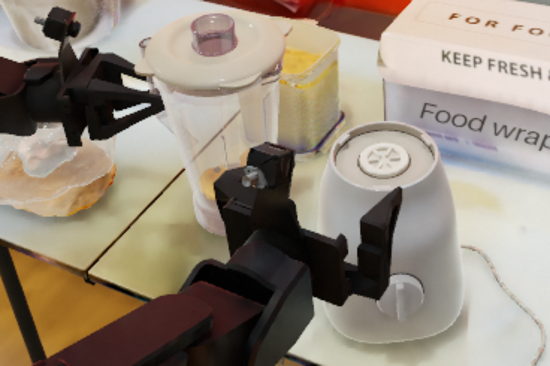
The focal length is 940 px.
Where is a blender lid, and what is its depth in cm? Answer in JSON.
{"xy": [241, 66], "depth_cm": 87.9}
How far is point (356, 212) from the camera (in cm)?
82.6
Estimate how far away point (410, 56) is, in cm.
103.3
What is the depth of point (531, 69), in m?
0.981
